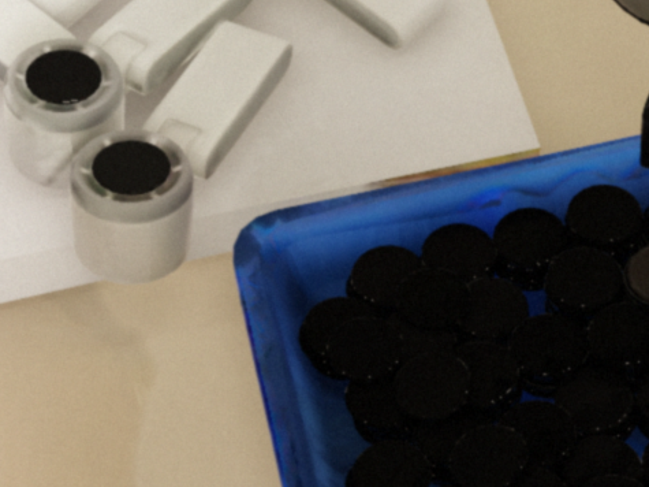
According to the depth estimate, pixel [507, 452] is 1.19 m from the camera.
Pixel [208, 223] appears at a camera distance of 1.28 m.
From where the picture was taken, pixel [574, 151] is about 1.29 m away.
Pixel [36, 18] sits 1.33 m from the camera.
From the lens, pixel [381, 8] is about 1.33 m away.
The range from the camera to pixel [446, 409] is 1.21 m.
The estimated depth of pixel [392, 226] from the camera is 1.29 m.
